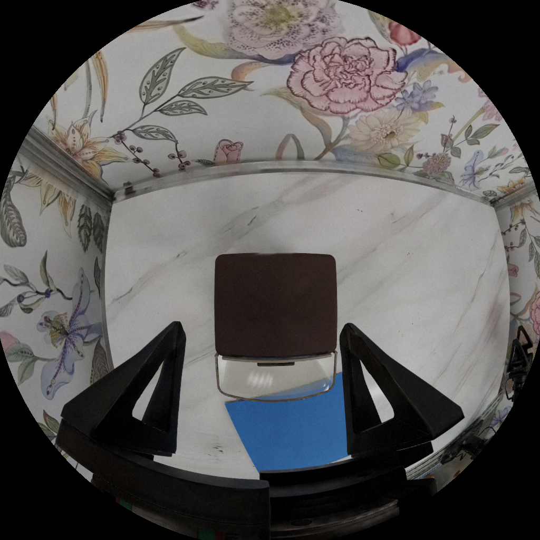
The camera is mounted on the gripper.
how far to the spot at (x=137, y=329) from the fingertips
24.6 centimetres from the fingertips.
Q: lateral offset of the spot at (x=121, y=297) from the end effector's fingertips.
Roughly 23.0 centimetres left for the spot at (x=121, y=297).
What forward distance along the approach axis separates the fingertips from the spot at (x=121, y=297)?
Approx. 11.4 centimetres.
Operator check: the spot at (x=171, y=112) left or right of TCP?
Left!
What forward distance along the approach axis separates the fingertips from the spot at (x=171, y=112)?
19.7 centimetres along the approach axis.
